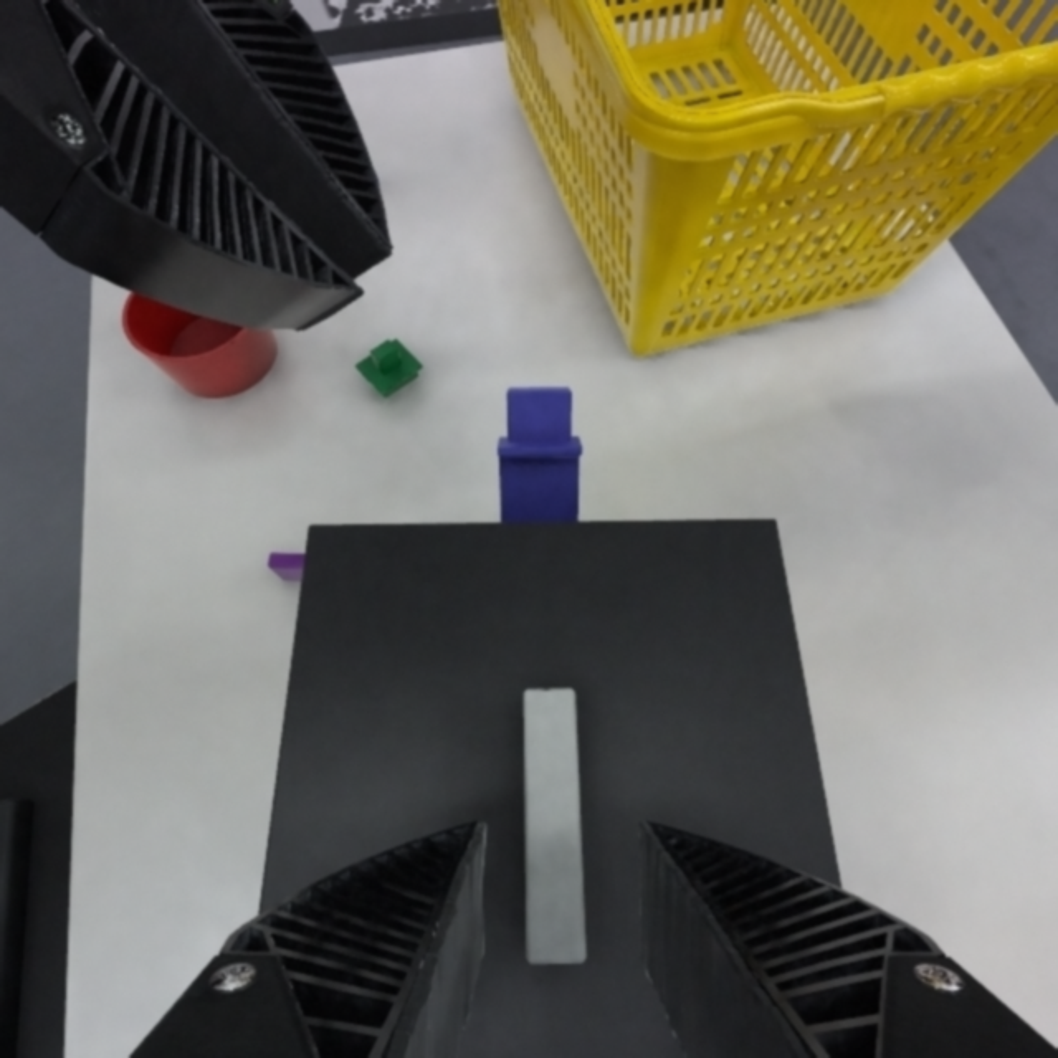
> how wide would u say the green key @ <404, 367> is
Something like 3.3cm.
